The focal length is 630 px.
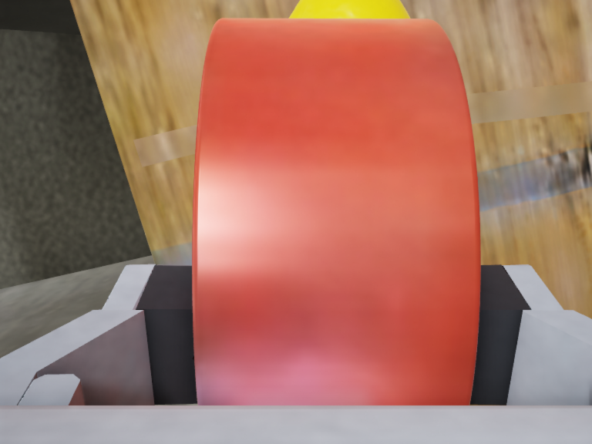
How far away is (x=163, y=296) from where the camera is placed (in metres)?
0.097

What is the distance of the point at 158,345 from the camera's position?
96mm

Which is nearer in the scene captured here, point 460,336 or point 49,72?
point 460,336

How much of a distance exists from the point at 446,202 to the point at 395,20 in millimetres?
43

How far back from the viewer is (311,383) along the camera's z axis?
0.090 meters

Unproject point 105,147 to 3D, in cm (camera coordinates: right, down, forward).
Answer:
(-35.6, -13.9, 117.6)

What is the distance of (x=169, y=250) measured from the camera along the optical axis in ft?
1.003

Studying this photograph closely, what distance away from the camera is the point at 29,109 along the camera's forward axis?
3.810ft

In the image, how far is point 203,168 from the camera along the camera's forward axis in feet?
0.289

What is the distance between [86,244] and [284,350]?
1.210 m

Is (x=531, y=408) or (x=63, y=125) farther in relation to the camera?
(x=63, y=125)

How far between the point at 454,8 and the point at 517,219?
0.101 m

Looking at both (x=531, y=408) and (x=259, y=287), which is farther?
(x=259, y=287)

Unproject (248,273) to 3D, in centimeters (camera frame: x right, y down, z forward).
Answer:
(-0.6, 0.7, 8.6)

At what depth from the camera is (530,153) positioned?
0.289 metres

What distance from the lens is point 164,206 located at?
300 millimetres

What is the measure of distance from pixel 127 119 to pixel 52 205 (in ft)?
3.273
